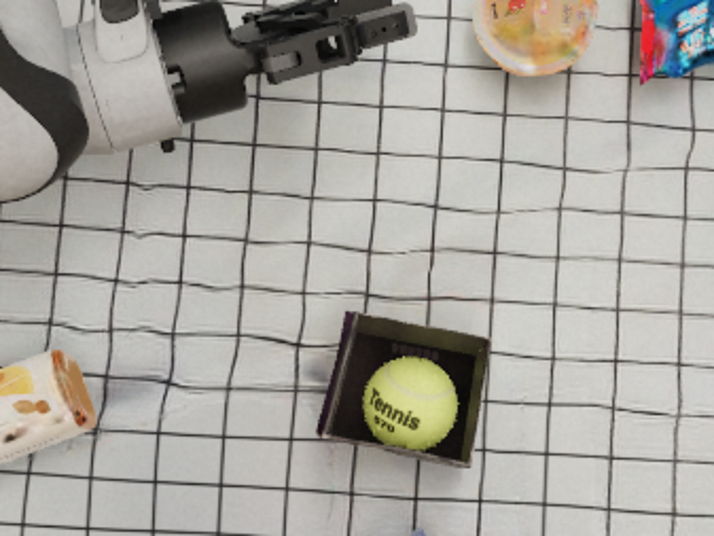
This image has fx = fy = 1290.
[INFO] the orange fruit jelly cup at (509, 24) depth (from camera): 96.1 cm
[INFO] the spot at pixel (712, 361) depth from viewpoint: 96.4 cm
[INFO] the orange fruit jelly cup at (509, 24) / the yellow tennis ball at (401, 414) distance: 30.2 cm
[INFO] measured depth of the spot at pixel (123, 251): 98.6 cm
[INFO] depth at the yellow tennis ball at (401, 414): 89.2 cm
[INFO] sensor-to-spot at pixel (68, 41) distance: 83.4 cm
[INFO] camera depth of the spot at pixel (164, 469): 95.4 cm
